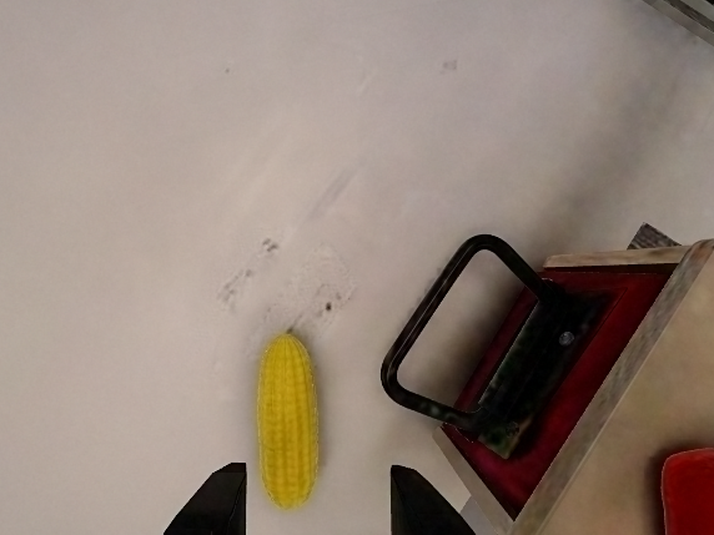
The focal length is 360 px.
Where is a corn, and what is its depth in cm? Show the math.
Position in the image: (285, 417)
Endpoints: (258, 422), (318, 422)
Size in the image = 318 - 258 = 60 px
Actual size ≈ 3.3 cm
Depth = focal length · actual size / size in the image = 360 · 3.3 / 60 = 19.8 cm
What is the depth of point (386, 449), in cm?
22.5
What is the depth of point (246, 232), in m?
0.234
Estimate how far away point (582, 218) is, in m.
0.239
